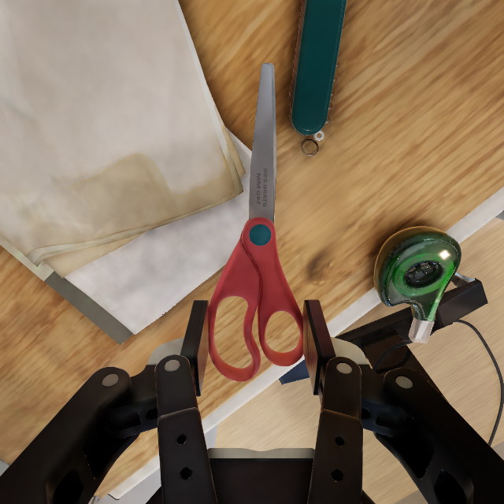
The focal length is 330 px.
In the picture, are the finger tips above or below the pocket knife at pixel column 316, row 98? In the picture, the finger tips are below the pocket knife at pixel column 316, row 98.
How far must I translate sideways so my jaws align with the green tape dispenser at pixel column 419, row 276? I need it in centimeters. Relative to the jaws, the side-to-side position of the green tape dispenser at pixel column 419, row 276 is 10.6 cm right.
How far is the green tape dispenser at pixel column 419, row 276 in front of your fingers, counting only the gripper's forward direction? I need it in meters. Moving straight along its axis, the tool tip reaches the level of the green tape dispenser at pixel column 419, row 276 after 0.053 m.
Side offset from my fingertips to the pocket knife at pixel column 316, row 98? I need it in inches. The TCP must translate sideways to align with the pocket knife at pixel column 316, row 98, by 1.3 in right.
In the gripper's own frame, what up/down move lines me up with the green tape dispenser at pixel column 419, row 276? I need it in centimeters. For the arm to point straight at the green tape dispenser at pixel column 419, row 276, its up/down shift in gripper coordinates is 1.2 cm down.
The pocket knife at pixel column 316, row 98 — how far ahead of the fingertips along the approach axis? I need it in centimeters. Only counting the approach direction, the pocket knife at pixel column 316, row 98 is forward of the fingertip plane by 6.7 cm.
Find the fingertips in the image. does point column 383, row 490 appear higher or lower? Point column 383, row 490 is lower in the image.
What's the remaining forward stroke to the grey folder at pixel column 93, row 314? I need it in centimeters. The forward distance from the fingertips along the gripper's pointing direction to the grey folder at pixel column 93, row 314 is 5.6 cm.
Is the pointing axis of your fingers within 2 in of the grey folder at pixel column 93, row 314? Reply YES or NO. NO.
